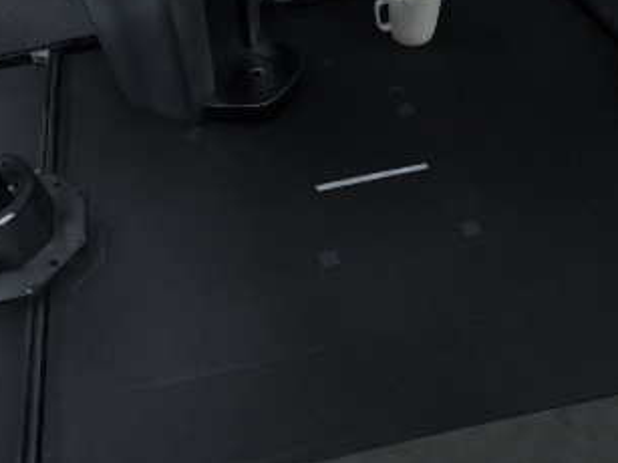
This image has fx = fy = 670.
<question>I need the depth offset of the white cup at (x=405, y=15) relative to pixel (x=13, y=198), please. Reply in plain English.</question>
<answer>Subtracting the depth of pixel (x=13, y=198) from that of the white cup at (x=405, y=15) gives 27.2 centimetres.</answer>
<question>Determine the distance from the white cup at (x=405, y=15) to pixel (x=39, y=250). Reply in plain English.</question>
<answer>The distance from the white cup at (x=405, y=15) to pixel (x=39, y=250) is 62.0 centimetres.</answer>
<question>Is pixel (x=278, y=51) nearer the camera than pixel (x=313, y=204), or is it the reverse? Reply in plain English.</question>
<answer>Of pixel (x=278, y=51) and pixel (x=313, y=204), the camera is closer to pixel (x=313, y=204).</answer>
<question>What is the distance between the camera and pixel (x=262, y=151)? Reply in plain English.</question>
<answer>In camera coordinates, pixel (x=262, y=151) has a depth of 91.9 centimetres.</answer>
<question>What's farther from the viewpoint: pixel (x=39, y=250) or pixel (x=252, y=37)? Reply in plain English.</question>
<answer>For pixel (x=39, y=250) versus pixel (x=252, y=37), the deeper object is pixel (x=252, y=37).</answer>
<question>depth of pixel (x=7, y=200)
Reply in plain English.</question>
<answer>The photo places pixel (x=7, y=200) at a depth of 71.7 centimetres.</answer>
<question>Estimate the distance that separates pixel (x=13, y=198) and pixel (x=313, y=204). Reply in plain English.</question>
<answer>In the real scene, pixel (x=13, y=198) and pixel (x=313, y=204) are separated by 36.1 centimetres, point to point.</answer>
